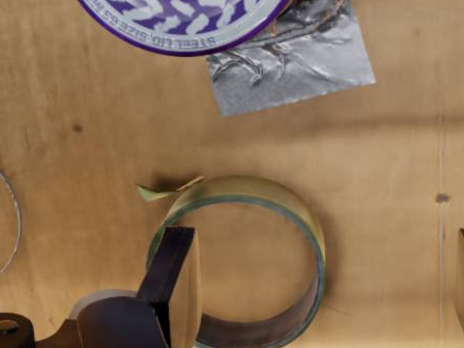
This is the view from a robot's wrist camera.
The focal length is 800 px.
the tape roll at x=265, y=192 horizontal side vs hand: left
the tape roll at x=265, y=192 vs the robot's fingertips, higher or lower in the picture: higher
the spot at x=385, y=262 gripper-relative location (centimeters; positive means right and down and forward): (3, 9, 18)
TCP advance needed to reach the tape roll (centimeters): 16
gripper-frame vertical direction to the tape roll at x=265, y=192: down
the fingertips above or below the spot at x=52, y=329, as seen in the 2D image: above
